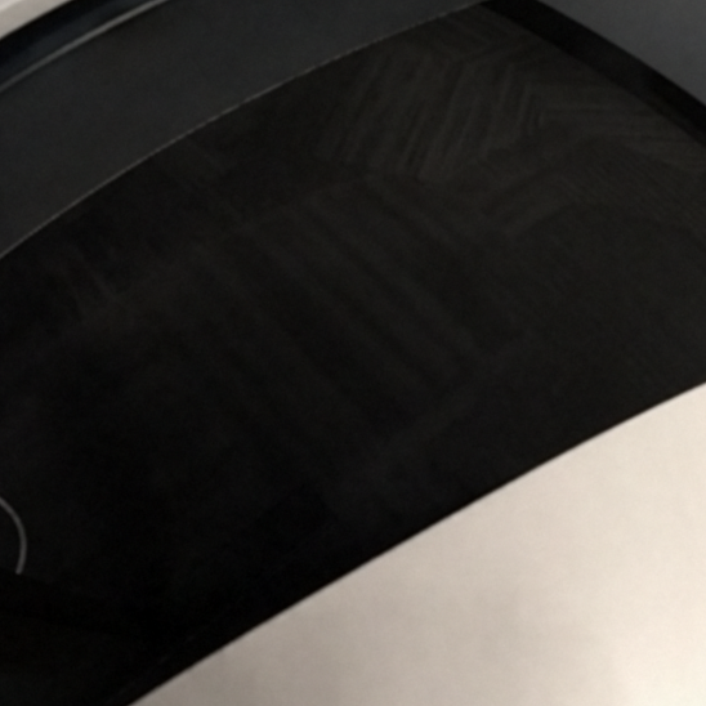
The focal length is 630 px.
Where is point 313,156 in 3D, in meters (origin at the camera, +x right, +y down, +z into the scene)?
(-0.076, -0.390, 1.209)

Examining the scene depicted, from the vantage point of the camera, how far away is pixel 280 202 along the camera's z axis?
1149 millimetres

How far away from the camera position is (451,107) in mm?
1290

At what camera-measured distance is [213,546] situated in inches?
33.28

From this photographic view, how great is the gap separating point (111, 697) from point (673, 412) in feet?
2.55

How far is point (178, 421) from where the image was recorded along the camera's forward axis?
0.94 metres

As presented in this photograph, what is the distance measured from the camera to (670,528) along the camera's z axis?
17.2cm

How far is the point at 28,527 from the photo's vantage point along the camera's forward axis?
2.803ft

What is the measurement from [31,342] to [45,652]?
687 millimetres

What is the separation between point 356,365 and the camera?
98.4 centimetres

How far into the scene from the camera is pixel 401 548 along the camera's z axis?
17.1 cm

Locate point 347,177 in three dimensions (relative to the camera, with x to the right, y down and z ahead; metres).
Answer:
(-0.011, -0.338, 1.181)

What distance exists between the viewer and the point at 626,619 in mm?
159

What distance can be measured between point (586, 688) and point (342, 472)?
75.9 cm

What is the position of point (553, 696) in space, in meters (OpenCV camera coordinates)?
(0.056, 0.093, 0.149)

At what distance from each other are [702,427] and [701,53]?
1.34 meters
